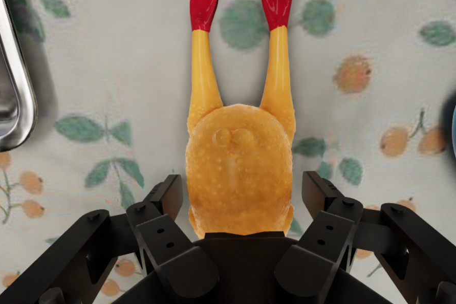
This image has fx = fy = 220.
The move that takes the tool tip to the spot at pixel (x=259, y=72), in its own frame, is 1.2 centimetres right, 7.4 centimetres up and 1.8 centimetres forward.
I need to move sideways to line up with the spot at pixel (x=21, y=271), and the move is 20.0 centimetres left.
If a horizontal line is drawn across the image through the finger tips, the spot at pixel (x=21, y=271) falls below it.
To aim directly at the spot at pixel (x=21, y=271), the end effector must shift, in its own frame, down.
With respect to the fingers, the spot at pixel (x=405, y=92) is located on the right.
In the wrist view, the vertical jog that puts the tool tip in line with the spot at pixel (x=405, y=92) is 6.0 centimetres up.
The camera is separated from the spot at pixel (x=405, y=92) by 15.2 centimetres.
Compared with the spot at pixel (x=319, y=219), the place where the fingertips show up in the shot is higher.
